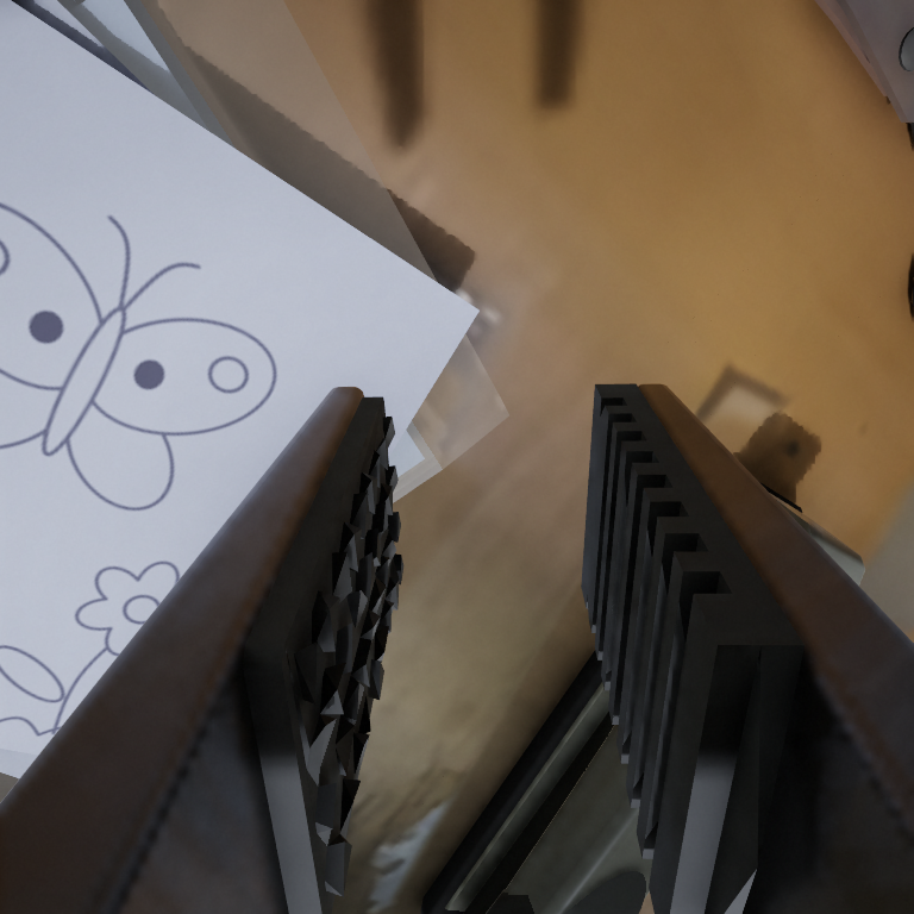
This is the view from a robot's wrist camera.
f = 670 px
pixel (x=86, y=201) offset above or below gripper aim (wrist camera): 0.026 m up
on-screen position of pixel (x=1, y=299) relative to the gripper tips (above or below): above
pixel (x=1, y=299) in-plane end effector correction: 0.075 m to the left, 0.012 m up
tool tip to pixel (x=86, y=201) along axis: 0.043 m
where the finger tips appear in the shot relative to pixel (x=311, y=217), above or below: below
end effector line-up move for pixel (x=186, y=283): 0.050 m to the left, 0.013 m up
